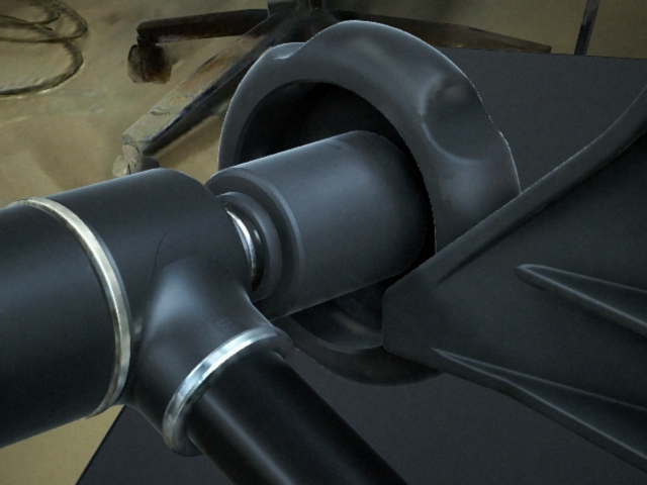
Point column 168, row 185 or point column 297, row 325: which one is farther away from the camera? Point column 297, row 325.
Point column 397, row 193 or point column 29, row 385: which one is farther away from the camera? Point column 397, row 193.
What is the distance between the camera and point column 333, row 209? Measure in centimetres. 29.6cm.
